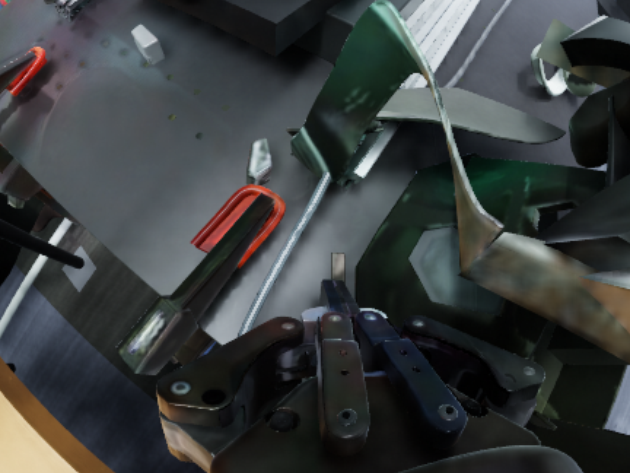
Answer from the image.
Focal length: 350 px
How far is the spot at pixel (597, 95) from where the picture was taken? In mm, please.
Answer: 147 millimetres
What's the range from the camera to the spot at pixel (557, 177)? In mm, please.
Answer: 159 millimetres
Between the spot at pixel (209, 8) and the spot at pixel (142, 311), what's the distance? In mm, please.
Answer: 966 millimetres
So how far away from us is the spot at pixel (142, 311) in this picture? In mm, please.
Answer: 942 millimetres
